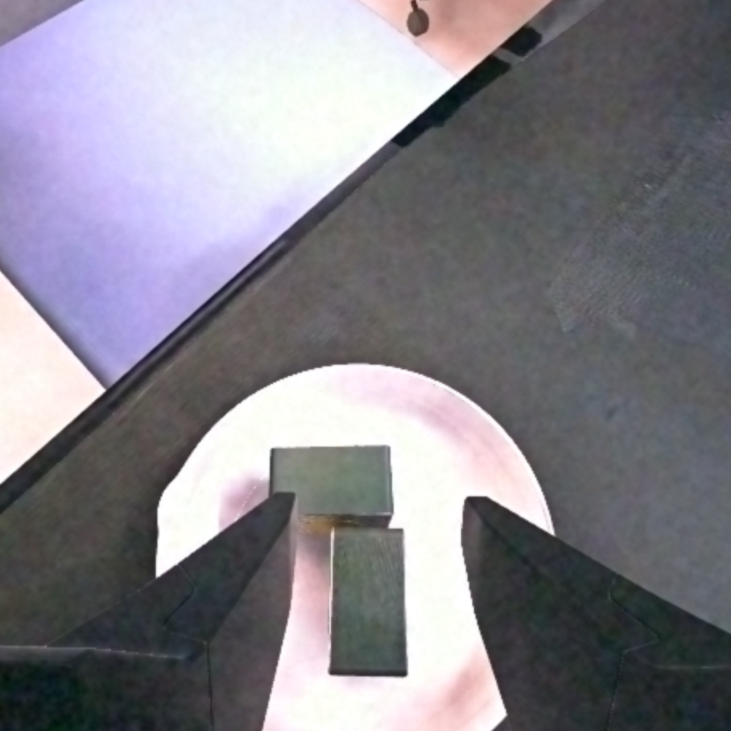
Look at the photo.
* **camera-to-point at (598, 723) distance (millimeters):** 60
* **3D distance between the point at (307, 400) and the point at (604, 487) (millimeters):** 111
* **the point at (574, 49) distance from lens (millimeters):** 309
* **the point at (588, 612)-the point at (307, 400) closer to camera:** point at (588, 612)
* **the point at (598, 723) to the point at (574, 49) straight line (millimeters):** 335
* **true distance the point at (392, 296) to the point at (588, 612) (millimeters):** 182
* **the point at (235, 320) depth estimate (millimeters):** 227
* **farther from camera (the point at (392, 296) vs the point at (604, 487)):** point at (392, 296)
